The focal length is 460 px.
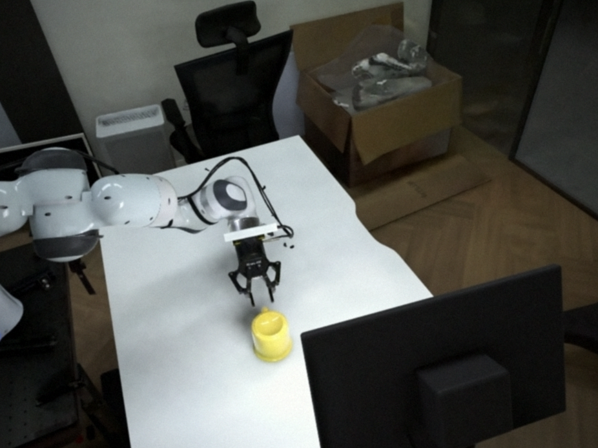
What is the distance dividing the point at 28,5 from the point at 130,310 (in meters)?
1.759

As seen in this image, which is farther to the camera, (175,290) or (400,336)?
(175,290)

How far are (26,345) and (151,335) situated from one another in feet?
0.929

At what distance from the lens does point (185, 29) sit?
8.266 feet

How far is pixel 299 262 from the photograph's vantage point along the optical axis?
1.341m

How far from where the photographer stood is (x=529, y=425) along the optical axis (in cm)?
168.0

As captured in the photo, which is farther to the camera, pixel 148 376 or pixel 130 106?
pixel 130 106

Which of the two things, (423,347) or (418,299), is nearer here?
(423,347)

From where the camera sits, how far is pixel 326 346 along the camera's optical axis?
51.7 cm

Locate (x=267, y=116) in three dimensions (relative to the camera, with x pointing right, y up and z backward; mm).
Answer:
(-153, 522, -2247)

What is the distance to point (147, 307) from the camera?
124.7 centimetres

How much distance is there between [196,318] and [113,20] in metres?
1.851

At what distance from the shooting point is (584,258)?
225.2 centimetres

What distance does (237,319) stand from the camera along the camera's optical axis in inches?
47.39

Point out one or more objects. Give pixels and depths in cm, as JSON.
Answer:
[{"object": "black chair", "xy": [219, 116], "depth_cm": 203.5}, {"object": "yellow cup", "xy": [268, 335], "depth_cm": 105.9}, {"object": "open carton", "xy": [407, 102], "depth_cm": 252.1}]

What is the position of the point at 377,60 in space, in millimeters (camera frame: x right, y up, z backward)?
(443, 927, -2612)

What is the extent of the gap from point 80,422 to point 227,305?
42.5 centimetres

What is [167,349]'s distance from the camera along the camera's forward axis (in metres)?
1.146
